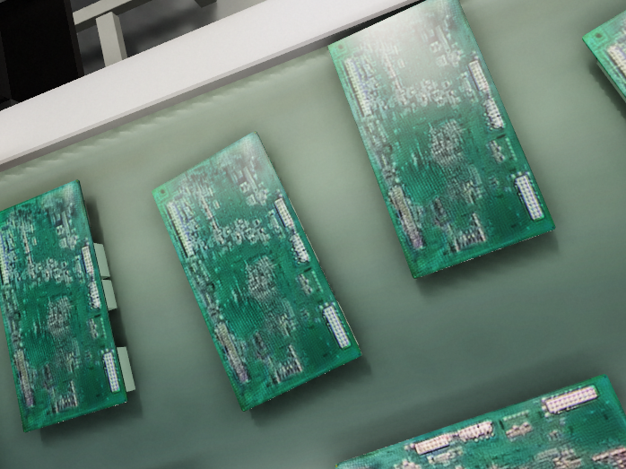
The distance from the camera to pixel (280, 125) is 42.2 centimeters.
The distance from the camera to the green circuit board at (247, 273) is 39.5 centimeters.
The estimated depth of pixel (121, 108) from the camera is 44.2 centimeters.
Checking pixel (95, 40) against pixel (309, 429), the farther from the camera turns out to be pixel (95, 40).
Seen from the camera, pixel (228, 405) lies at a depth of 40.7 centimeters.
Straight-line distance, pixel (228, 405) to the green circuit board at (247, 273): 9.2 centimeters.
